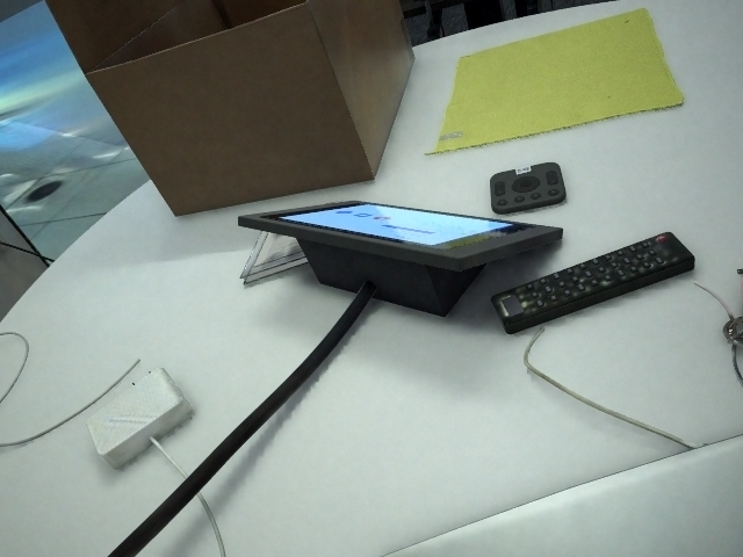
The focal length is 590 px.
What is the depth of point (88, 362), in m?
0.754
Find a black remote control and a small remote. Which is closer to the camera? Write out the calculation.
Black remote control: at (653, 261), depth: about 53.4 cm
Small remote: at (518, 186), depth: about 70.7 cm
Depths: 53.4 < 70.7
Answer: black remote control
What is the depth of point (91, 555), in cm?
51.9
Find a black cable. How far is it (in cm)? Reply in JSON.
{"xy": [171, 501], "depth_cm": 47.4}
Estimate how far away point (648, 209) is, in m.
0.614
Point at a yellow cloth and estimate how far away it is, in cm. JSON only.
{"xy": [520, 86], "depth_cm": 92.7}
